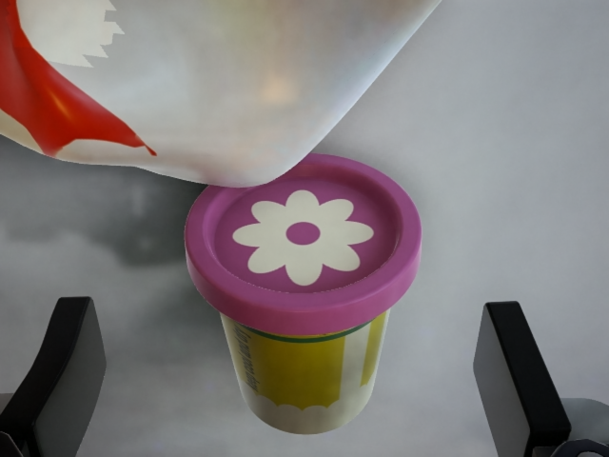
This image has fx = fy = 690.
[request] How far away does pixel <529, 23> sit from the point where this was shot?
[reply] approx. 15.6 centimetres
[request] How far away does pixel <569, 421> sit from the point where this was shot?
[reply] approx. 11.9 centimetres
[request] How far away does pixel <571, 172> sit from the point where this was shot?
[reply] approx. 17.6 centimetres
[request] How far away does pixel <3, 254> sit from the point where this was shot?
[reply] approx. 18.7 centimetres
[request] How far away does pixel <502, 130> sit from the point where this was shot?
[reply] approx. 17.0 centimetres
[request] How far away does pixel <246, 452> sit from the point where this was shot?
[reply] approx. 22.9 centimetres
